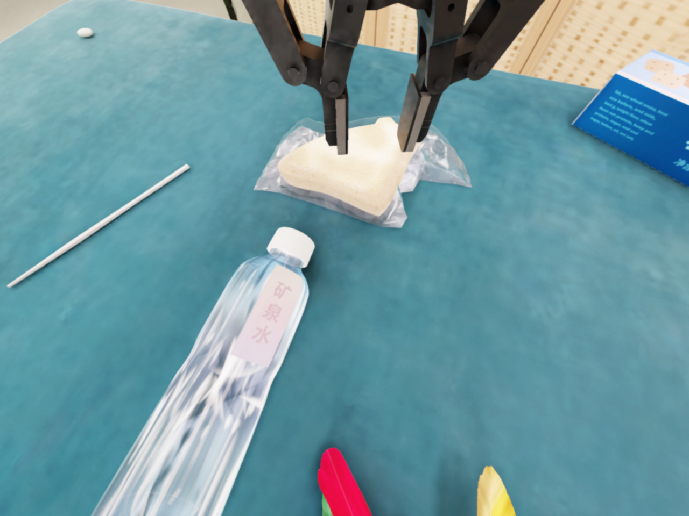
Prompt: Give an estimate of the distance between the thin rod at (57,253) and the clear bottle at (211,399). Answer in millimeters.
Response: 222 millimetres.

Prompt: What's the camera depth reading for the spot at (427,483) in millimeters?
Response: 149 millimetres.

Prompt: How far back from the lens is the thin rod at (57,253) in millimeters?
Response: 220 millimetres.

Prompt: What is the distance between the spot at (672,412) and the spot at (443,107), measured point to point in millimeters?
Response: 307 millimetres.

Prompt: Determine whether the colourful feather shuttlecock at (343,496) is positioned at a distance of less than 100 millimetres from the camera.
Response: No.

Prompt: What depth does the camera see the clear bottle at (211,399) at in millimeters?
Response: 125 millimetres.

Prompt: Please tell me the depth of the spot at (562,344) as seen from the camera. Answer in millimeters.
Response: 176 millimetres.

